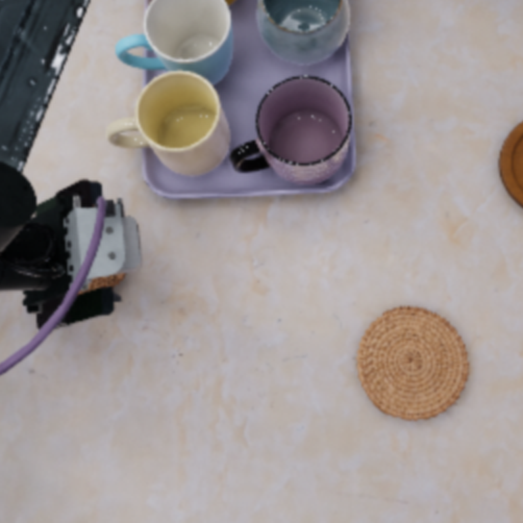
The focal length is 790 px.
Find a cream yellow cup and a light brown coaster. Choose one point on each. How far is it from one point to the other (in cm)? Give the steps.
Cream yellow cup: at (170, 100), depth ≈ 80.8 cm
Light brown coaster: at (416, 347), depth ≈ 77.1 cm
Difference across the image ≈ 34.5 cm
Depth difference = 80.8 - 77.1 = 3.7 cm
Distance = sqrt(difference across the image^2 + depth difference^2) = sqrt(34.5^2 + 3.7^2) = 34.7 cm
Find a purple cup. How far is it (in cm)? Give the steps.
Pixel: (302, 137)
Edge pixels: (283, 178), (303, 75)
Size in pixels = sqrt((303 - 283)^2 + (178 - 75)^2) = 105 px
Physical size ≈ 10.5 cm
Depth = focal length * physical size / size in pixels = 790 * 10.5 / 105 = 79.0 cm
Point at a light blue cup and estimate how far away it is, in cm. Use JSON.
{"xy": [197, 43], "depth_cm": 86.2}
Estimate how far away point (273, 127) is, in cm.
82.7
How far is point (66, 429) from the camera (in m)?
0.773
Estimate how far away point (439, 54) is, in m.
0.857
